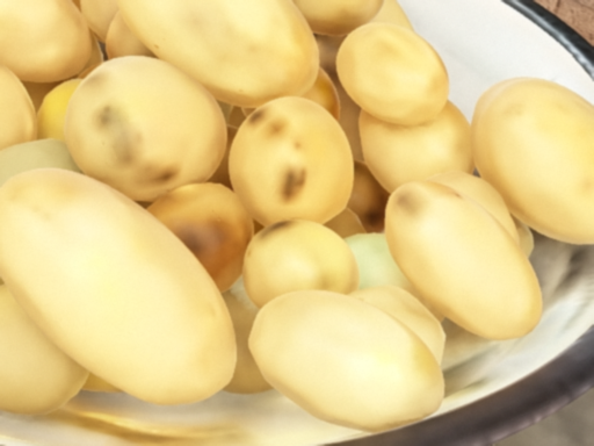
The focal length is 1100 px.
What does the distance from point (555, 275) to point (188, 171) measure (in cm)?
17.0

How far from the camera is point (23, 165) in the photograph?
1.436 ft

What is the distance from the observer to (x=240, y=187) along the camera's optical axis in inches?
17.40

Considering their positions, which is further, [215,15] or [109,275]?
[215,15]

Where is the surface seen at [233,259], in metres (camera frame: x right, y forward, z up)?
(-0.025, 0.437, -0.015)

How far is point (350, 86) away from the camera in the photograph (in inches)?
18.37

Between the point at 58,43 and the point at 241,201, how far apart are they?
116mm

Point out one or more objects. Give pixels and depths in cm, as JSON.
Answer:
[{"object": "peeled potato", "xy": [87, 254], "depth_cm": 36.0}]

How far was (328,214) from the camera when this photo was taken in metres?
0.449

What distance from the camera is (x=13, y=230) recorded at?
360mm

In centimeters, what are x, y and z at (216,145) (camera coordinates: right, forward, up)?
(-3.4, 45.7, 3.2)

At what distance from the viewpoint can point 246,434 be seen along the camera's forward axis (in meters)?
0.413

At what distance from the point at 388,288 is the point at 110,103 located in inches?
5.00

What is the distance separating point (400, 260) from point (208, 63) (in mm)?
120

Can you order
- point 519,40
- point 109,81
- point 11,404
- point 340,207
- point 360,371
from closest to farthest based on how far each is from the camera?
point 360,371
point 11,404
point 109,81
point 340,207
point 519,40

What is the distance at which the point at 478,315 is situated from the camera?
0.399m

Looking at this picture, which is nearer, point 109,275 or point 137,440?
point 109,275

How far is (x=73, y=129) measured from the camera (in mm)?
424
